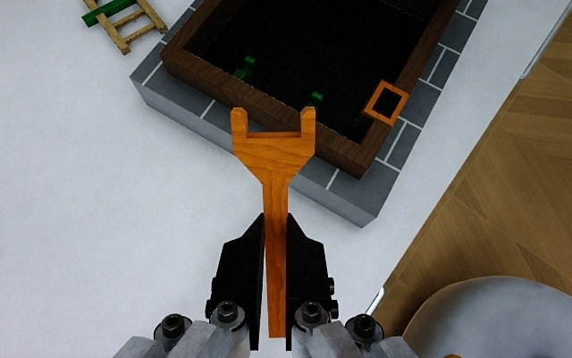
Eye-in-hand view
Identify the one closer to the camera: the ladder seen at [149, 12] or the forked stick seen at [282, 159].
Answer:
the forked stick
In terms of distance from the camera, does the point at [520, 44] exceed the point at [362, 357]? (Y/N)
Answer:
Y
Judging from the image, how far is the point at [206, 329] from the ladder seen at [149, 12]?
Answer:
12 inches
